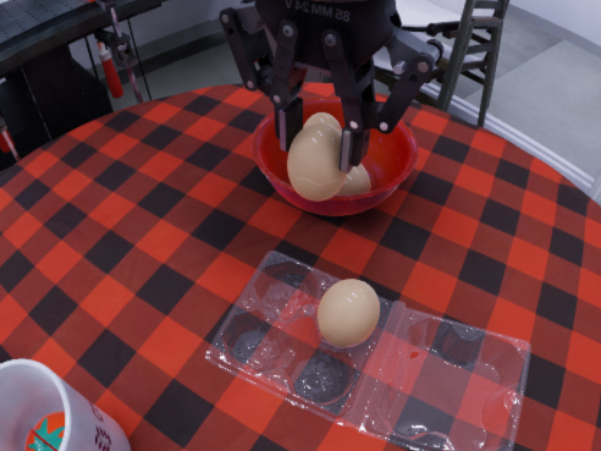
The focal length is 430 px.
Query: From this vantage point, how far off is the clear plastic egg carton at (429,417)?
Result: I'd estimate 28.1 centimetres.
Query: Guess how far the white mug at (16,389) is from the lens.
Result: Depth: 22.6 centimetres.
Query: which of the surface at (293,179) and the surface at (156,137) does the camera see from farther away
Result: The surface at (156,137), by depth.
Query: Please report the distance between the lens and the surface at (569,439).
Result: About 25.8 centimetres.
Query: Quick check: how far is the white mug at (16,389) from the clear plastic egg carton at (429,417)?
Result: Approximately 29.0 centimetres.
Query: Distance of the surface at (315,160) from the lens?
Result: Roughly 28.0 centimetres from the viewpoint.
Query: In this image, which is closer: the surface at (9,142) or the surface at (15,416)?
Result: Closer: the surface at (15,416)
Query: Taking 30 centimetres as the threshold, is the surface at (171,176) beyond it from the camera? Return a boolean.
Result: true
